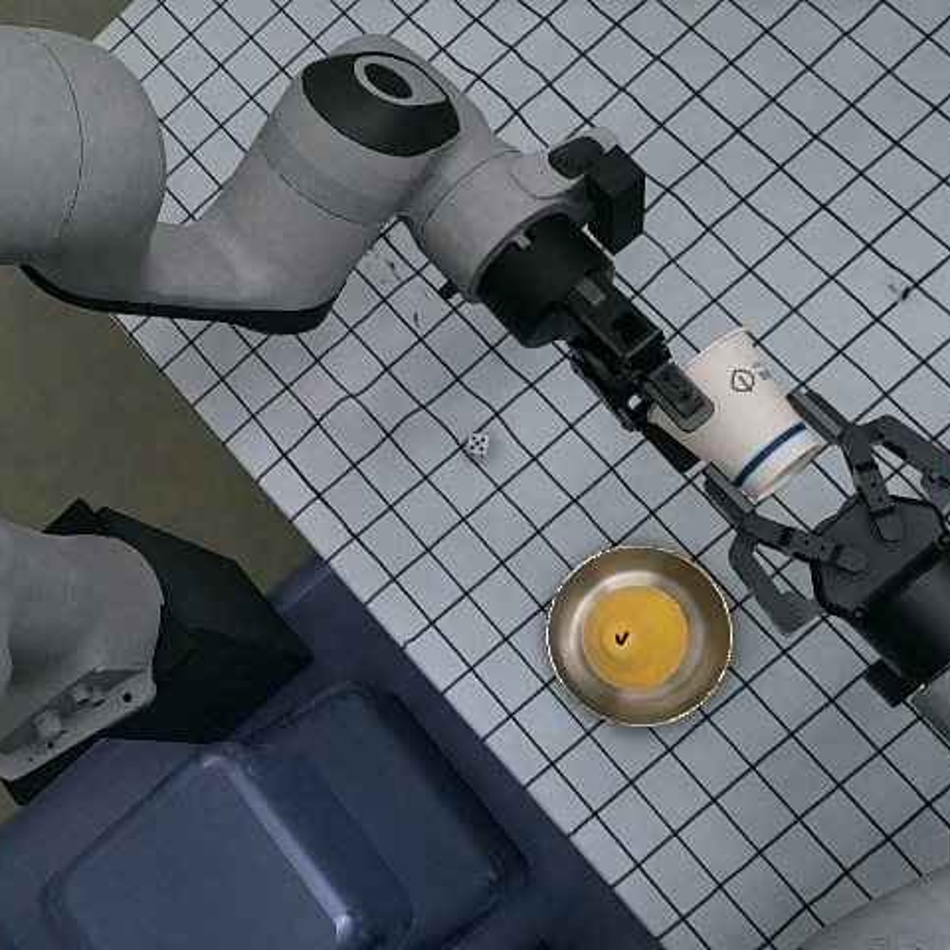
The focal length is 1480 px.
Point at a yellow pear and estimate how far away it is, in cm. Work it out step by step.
Pixel: (638, 642)
Endpoints: (634, 585), (634, 690)
Size in pixels = 690 - 585 = 105 px
Actual size ~ 7.6 cm
Distance from the camera = focal length * actual size / size in pixels = 1480 * 7.6 / 105 = 107.1 cm
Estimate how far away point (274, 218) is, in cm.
87.2
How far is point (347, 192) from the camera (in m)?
0.854
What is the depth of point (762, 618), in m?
1.094
